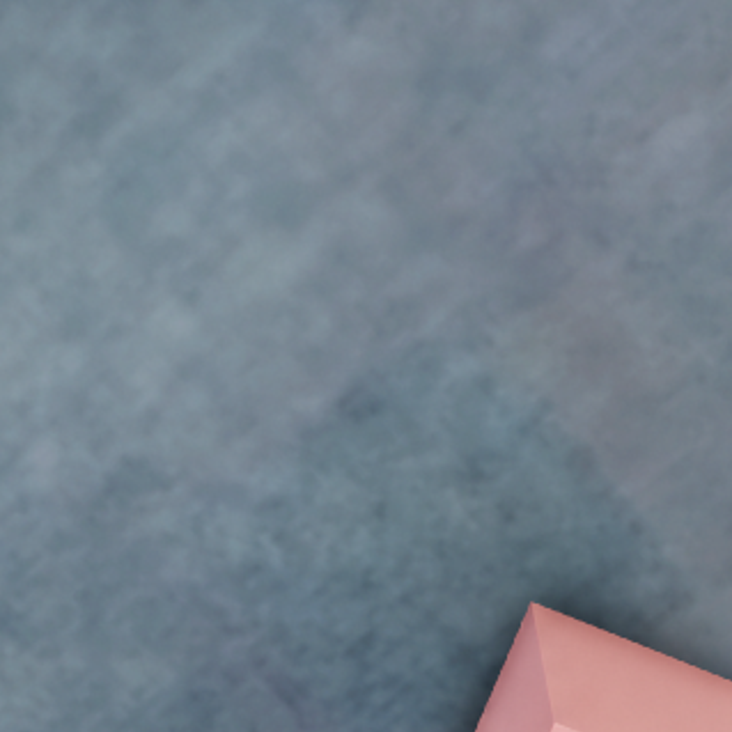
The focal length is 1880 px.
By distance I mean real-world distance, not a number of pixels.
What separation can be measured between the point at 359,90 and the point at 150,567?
131mm

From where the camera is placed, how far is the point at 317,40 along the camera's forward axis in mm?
442

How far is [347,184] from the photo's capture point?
451 mm

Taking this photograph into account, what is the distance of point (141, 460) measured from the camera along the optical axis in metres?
0.470

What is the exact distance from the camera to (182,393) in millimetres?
466

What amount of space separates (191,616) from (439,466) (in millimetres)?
75

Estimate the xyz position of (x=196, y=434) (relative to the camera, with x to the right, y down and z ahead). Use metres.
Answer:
(-0.042, 0.017, 0.468)

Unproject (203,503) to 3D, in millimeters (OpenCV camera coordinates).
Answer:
(-41, 35, 473)

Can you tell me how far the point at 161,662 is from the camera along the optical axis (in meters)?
0.485

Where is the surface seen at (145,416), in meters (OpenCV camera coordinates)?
(-0.054, 0.013, 0.467)

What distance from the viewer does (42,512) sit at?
475mm

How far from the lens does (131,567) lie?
478 mm

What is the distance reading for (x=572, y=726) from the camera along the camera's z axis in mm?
413

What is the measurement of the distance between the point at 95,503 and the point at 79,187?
8.0 cm

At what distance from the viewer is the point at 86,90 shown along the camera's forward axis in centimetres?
44.7
